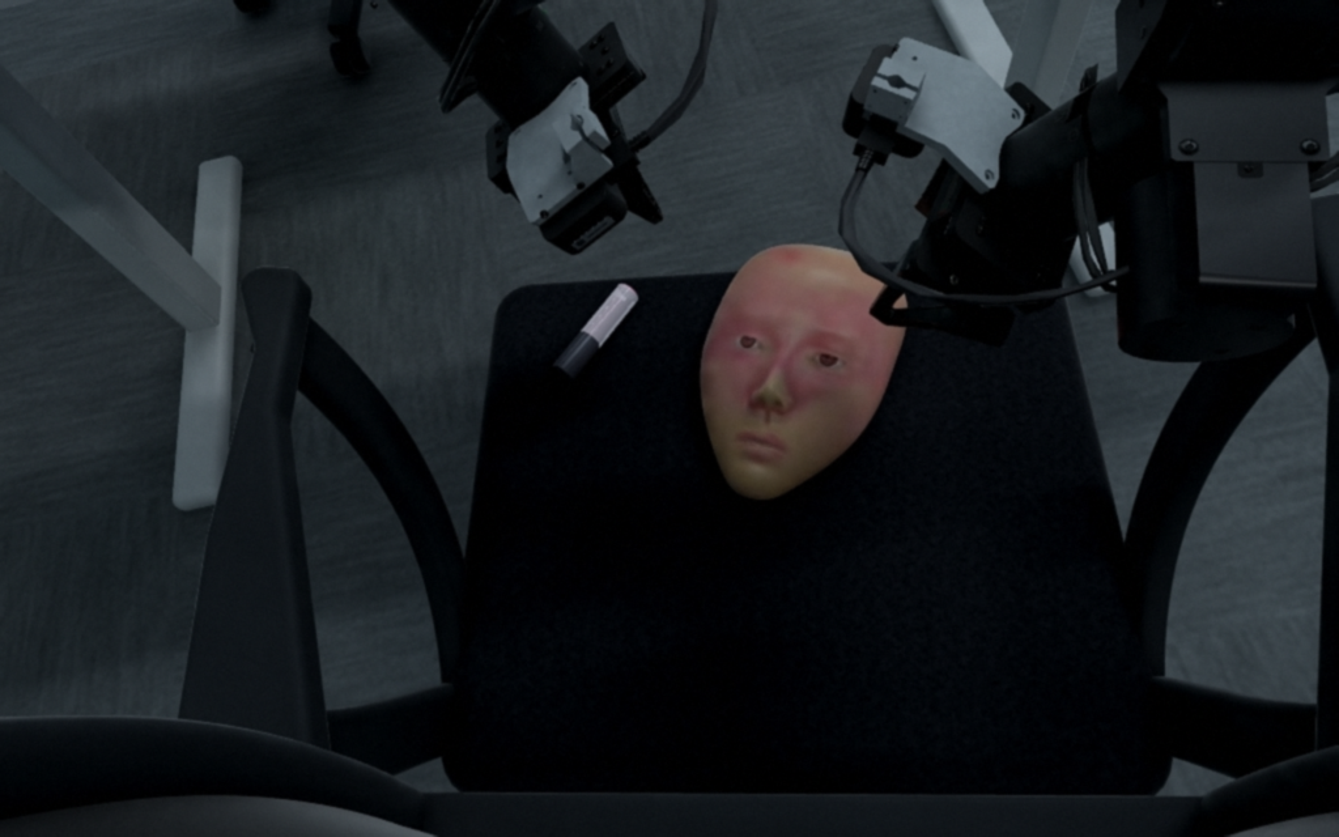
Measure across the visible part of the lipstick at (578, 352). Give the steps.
Real size: about 4.0 cm
Endpoints: (559, 376), (592, 336)
Size in the image = sqrt((592 - 559)^2 + (376 - 336)^2) = 52 px
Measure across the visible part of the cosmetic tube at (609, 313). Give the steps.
Real size: about 5.1 cm
Endpoints: (592, 336), (631, 288)
Size in the image = sqrt((631 - 592)^2 + (336 - 288)^2) = 62 px
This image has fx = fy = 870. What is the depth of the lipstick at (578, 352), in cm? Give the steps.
Distance = focal length * real size / size in the image = 870 * 4.0 / 52 = 66.9 cm
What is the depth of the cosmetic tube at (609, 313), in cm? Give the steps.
Distance = focal length * real size / size in the image = 870 * 5.1 / 62 = 71.6 cm
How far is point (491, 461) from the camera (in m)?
0.66
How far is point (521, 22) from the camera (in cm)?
44.2
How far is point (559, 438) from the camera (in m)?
0.66
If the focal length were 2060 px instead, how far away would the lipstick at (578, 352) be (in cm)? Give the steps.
Distance = focal length * real size / size in the image = 2060 * 4.0 / 52 = 158.5 cm
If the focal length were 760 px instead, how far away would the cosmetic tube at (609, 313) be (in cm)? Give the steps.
Distance = focal length * real size / size in the image = 760 * 5.1 / 62 = 62.5 cm
